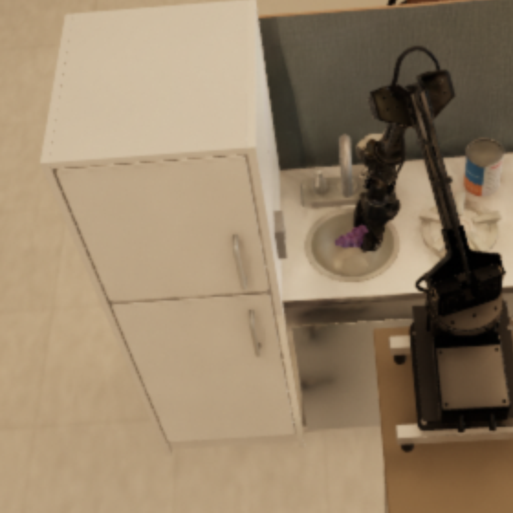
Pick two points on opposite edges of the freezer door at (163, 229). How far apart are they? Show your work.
True size ≈ 25.8 cm
Opposite edges: (82, 235), (258, 222)
Size in pixels = √((258 - 82)² + (235 - 222)²) = 176 px
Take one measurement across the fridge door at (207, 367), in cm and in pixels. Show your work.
True size ≈ 25.6 cm
Opposite edges: (139, 372), (281, 362)
Size in pixels = √((281 - 139)² + (372 - 362)²) = 142 px
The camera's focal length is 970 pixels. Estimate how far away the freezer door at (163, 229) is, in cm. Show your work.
Distance = focal length · true size / size in pixels = 970 · 25.8 / 176 = 142.2 cm
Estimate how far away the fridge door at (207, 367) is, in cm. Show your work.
Distance = focal length · true size / size in pixels = 970 · 25.6 / 142 = 174.9 cm
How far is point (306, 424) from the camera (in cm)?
192.4
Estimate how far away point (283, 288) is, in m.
1.605
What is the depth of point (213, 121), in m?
1.307
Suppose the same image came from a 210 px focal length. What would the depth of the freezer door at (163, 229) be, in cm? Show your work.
Distance = focal length · true size / size in pixels = 210 · 25.8 / 176 = 30.8 cm
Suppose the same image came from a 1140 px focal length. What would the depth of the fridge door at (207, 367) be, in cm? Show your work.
Distance = focal length · true size / size in pixels = 1140 · 25.6 / 142 = 205.5 cm
